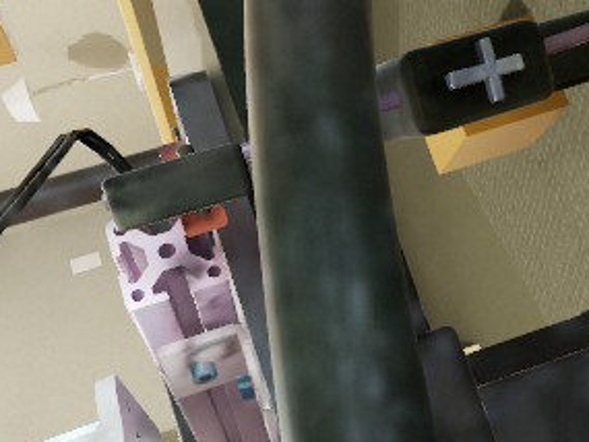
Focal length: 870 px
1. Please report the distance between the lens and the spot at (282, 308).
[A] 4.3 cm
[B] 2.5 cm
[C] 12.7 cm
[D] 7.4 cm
C
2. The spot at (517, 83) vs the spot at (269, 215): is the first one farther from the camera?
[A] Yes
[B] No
A
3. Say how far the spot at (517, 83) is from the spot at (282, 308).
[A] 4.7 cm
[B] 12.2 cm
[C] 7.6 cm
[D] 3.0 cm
B
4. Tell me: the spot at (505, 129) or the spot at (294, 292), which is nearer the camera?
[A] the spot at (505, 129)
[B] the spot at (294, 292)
B
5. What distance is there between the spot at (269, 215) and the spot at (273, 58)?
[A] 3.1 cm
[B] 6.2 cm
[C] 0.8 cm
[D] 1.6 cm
A
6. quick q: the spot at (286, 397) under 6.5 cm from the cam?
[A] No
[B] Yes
A
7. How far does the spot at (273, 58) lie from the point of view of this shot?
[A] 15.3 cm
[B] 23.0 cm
A
